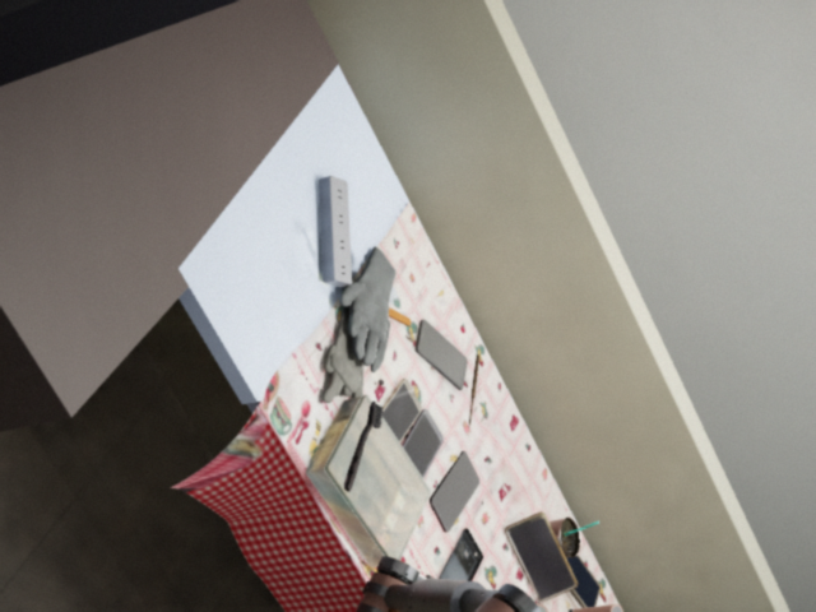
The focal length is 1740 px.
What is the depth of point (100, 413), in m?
3.655
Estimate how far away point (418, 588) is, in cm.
248.9
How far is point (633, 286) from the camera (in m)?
3.250
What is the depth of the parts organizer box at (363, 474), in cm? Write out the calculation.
Actual span ~ 25.1 cm
Edge pixels: (330, 424), (409, 542)
Span in pixels = sqrt((409 - 330)**2 + (542 - 424)**2) = 142 px
Distance = focal length * actual span / span in pixels = 1740 * 25.1 / 142 = 307.6 cm
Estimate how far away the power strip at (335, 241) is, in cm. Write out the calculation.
Actual span ~ 19.5 cm
Edge pixels: (333, 176), (337, 286)
Span in pixels = sqrt((337 - 333)**2 + (286 - 176)**2) = 110 px
Distance = focal length * actual span / span in pixels = 1740 * 19.5 / 110 = 308.5 cm
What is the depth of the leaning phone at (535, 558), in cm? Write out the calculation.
Actual span ~ 8.4 cm
Edge pixels: (521, 566), (560, 547)
Span in pixels = sqrt((560 - 521)**2 + (566 - 547)**2) = 43 px
Distance = focal length * actual span / span in pixels = 1740 * 8.4 / 43 = 339.9 cm
